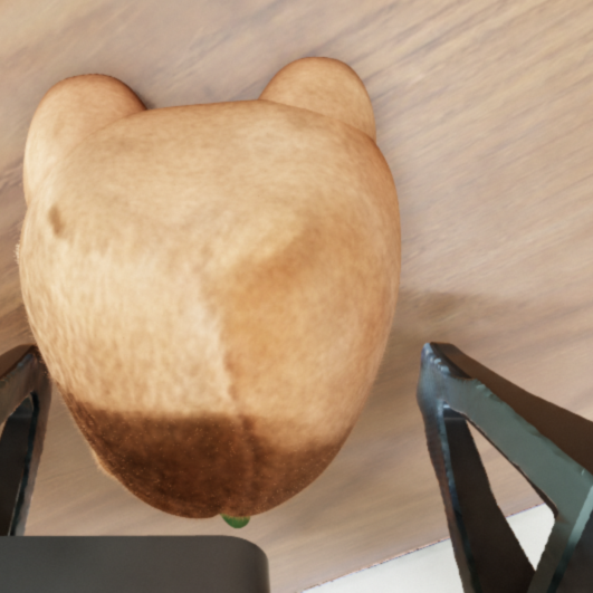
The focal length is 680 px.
The side of the gripper that pixel 560,22 is on is the right.
From the end effector fingertips to pixel 104,79 it is 7.1 centimetres.
Looking down the gripper's axis, the fingertips are behind pixel 560,22 by 4.0 centimetres.
